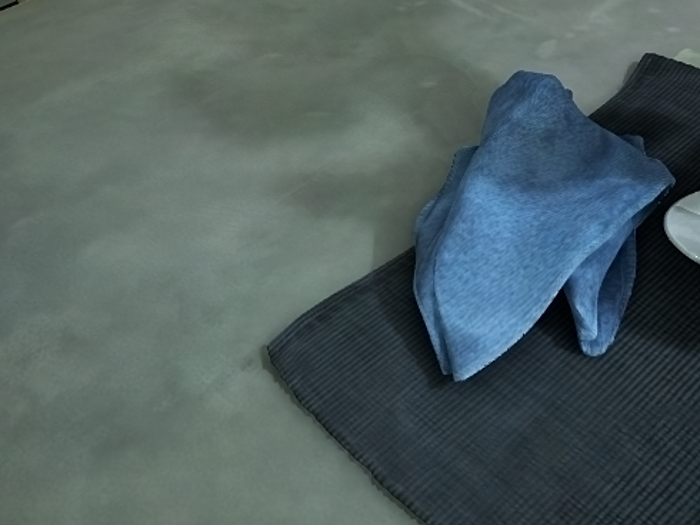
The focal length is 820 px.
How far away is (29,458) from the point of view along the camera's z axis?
368 millimetres

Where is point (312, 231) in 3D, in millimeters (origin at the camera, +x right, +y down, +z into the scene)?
(-20, -17, 448)

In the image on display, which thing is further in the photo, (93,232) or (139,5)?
(139,5)

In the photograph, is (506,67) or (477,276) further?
(506,67)

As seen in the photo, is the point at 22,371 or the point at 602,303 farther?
the point at 22,371

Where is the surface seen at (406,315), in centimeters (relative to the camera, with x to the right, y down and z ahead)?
(2.7, 2.5, 39.1)

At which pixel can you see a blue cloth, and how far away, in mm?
[525,182], 398 mm

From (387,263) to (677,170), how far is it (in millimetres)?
167

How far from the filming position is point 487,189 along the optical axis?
38.8 centimetres

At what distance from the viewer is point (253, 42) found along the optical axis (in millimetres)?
601

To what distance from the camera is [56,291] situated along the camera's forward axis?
1.450 feet

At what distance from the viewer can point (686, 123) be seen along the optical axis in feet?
1.528

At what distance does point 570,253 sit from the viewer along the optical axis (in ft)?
1.193

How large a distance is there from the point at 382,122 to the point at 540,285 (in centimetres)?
19.0

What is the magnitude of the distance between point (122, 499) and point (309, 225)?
0.574ft

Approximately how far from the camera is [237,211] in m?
0.469

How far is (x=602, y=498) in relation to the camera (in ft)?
1.026

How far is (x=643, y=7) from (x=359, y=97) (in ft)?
0.696
